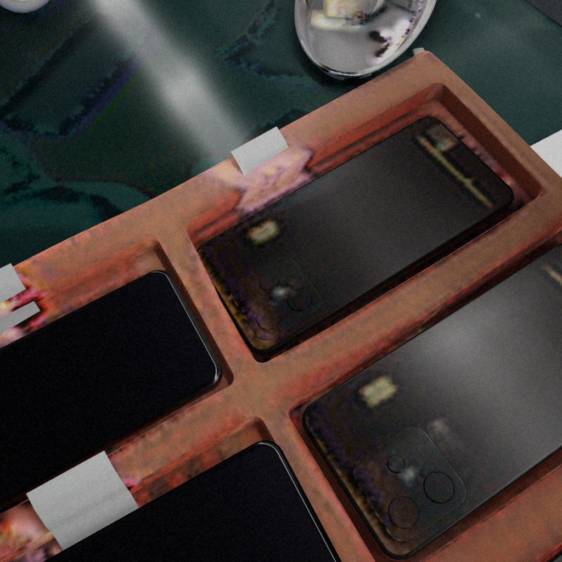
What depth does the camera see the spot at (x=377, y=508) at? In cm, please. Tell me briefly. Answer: Roughly 23.8cm from the viewpoint.
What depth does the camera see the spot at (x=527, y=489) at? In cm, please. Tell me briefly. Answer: Roughly 23.8cm from the viewpoint.
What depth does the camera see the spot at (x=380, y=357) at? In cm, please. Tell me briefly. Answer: Roughly 28.0cm from the viewpoint.
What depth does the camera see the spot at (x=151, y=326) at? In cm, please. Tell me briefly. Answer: Roughly 29.1cm from the viewpoint.
